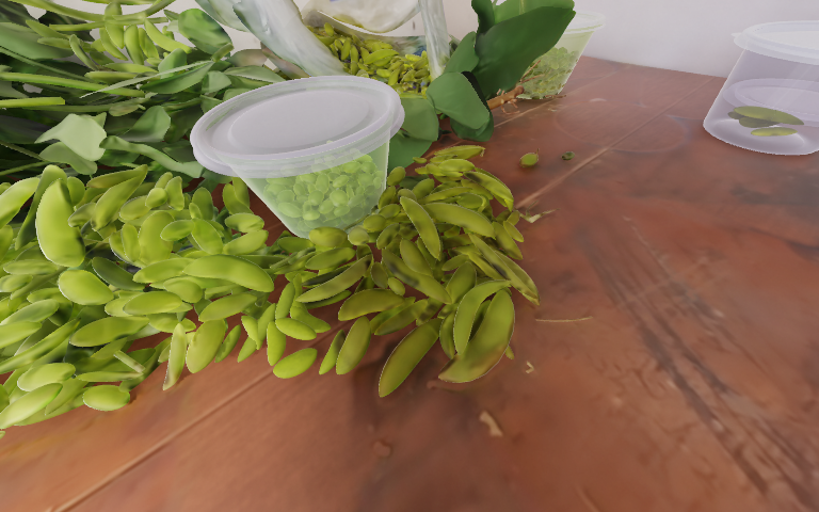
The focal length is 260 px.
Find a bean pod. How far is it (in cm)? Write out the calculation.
Location: (359, 305)
Endpoints: (340, 308), (399, 294)
Size in the image = √((399 − 340)² + (308 − 294)²) = 61 px
Actual size ≈ 3.1 cm
Distance from the camera = focal length × actual size / size in the image = 260 × 3.1 / 61 = 13.2 cm
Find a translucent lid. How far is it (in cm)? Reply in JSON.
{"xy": [796, 33], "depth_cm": 21.7}
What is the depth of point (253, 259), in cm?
14.0
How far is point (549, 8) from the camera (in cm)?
23.9
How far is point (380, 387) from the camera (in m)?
0.116
